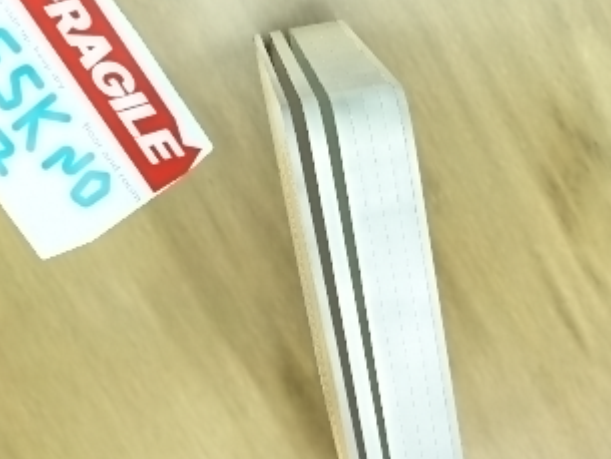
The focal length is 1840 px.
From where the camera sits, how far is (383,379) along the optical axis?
24.0 cm

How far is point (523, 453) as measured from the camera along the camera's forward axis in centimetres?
34.9

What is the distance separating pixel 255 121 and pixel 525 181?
5.1 cm

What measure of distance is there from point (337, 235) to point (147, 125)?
10.3 cm

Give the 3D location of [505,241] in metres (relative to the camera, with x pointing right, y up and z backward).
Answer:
(0.037, -0.002, -0.341)

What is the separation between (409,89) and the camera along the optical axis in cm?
33.3

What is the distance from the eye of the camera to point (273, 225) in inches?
13.26

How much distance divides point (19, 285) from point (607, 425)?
11.3 centimetres

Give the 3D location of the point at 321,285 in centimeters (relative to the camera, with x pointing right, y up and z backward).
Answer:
(0.2, -0.7, -23.6)

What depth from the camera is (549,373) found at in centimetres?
34.6

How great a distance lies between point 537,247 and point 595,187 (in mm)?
15

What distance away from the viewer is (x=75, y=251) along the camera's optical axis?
33.5 cm

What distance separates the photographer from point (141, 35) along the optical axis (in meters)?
0.328

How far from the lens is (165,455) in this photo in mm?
344

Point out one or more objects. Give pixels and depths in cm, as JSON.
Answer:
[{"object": "white book", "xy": [367, 219], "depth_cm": 23.5}]
